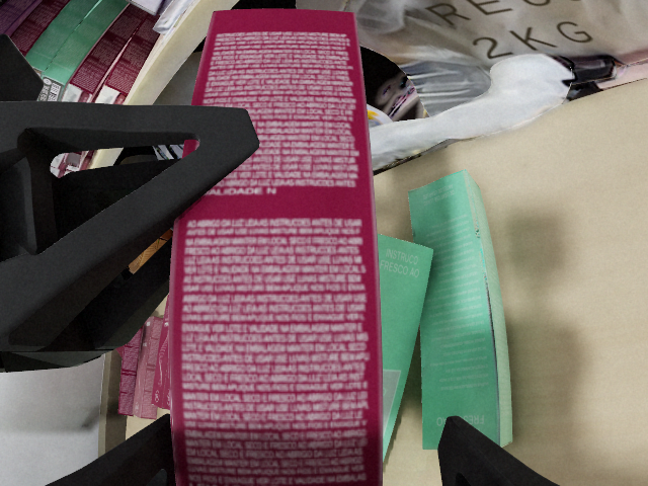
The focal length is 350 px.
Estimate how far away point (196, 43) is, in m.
0.180
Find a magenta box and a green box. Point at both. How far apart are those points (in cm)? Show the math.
Magenta box: at (272, 308), depth ~ 7.7 cm
Green box: at (477, 373), depth ~ 17.7 cm
Gap in the image plane ~ 10.5 cm
Depth gap = 17.7 - 7.7 = 10.0 cm
Distance = sqrt(gap in the image plane**2 + depth gap**2) = sqrt(10.5**2 + 10.0**2) = 14.5 cm
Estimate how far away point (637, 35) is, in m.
0.126
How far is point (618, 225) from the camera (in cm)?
16.1
